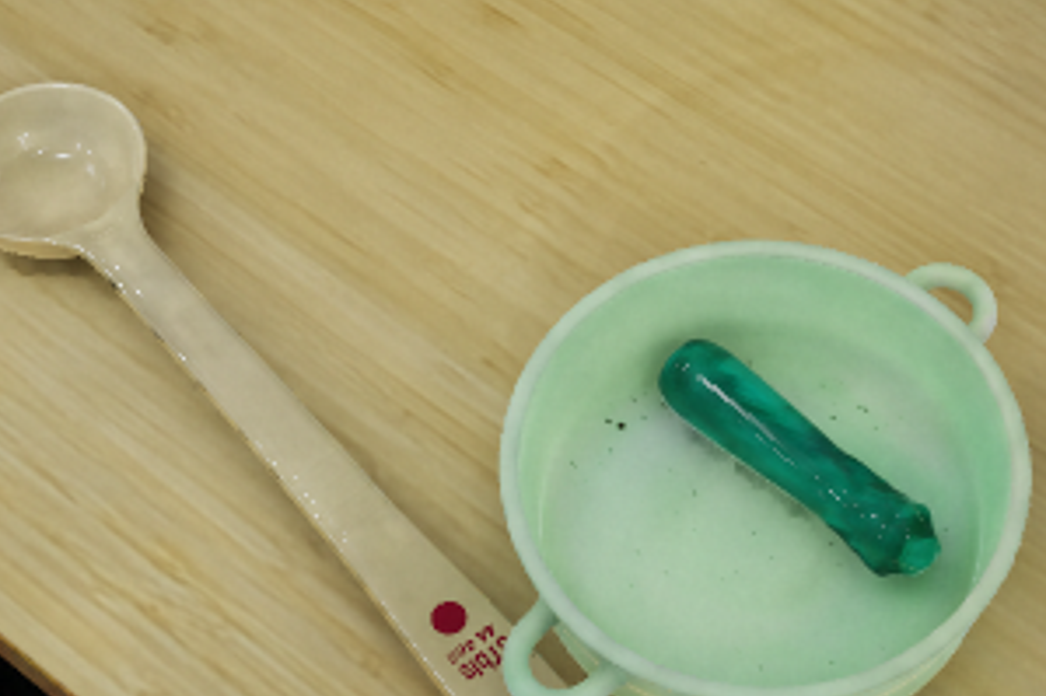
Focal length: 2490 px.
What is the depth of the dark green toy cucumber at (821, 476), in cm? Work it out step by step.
Real size ≈ 10.3 cm
Endpoints: (671, 356), (930, 564)
Apparent size = sqrt((930 - 671)^2 + (564 - 356)^2) = 332 px
Distance from the camera = focal length * real size / apparent size = 2490 * 10.3 / 332 = 77.2 cm
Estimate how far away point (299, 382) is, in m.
0.800
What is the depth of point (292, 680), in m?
0.733
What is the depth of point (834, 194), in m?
0.863
